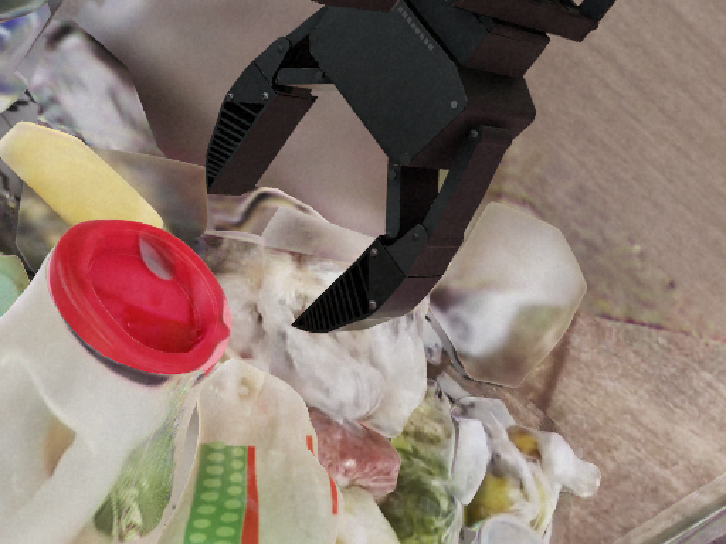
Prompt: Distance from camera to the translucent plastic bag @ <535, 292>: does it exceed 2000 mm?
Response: No

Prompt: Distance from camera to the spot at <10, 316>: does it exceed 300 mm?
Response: Yes

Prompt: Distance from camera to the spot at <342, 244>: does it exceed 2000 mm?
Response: No

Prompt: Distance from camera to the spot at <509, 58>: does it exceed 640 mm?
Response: No

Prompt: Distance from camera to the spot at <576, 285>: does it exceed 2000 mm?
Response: No

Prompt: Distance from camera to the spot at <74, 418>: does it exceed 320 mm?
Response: Yes

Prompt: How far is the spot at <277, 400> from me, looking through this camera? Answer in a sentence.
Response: I'd estimate 671 mm.

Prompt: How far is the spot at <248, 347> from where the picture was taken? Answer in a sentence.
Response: I'd say 884 mm.

